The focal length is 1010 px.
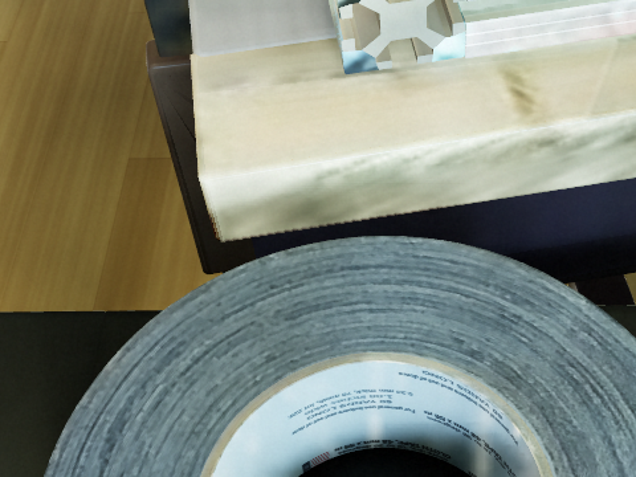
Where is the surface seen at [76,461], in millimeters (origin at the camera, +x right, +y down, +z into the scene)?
(-56, 52, 239)

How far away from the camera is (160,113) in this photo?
0.39 metres

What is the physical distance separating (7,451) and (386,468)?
110 millimetres

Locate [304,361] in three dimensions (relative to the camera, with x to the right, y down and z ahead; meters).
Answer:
(-0.003, 0.030, 0.250)

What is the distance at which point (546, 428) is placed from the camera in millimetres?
233

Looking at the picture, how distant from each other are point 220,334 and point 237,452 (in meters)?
0.03

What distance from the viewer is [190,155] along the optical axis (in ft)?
1.35

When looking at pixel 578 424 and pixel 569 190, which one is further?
pixel 569 190

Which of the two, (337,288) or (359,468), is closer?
(337,288)

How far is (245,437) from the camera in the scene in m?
0.25

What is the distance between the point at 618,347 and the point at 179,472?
10.9cm

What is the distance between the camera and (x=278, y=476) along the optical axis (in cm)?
27.4

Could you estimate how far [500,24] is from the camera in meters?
0.30

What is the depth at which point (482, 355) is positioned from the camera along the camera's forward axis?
24.7cm

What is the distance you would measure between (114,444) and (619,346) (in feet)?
0.41

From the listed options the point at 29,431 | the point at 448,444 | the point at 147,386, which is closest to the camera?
the point at 147,386

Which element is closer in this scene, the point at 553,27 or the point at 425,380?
the point at 425,380

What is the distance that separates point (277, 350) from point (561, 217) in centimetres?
13.2

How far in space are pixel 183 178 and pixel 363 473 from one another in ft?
0.59

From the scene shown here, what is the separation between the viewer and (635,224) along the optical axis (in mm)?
348

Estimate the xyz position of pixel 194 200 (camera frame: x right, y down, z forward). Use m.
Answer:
(-0.052, -0.016, 0.432)

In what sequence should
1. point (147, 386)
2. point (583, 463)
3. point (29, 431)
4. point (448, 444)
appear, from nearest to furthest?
point (583, 463) → point (147, 386) → point (448, 444) → point (29, 431)

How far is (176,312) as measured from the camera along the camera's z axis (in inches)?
10.32
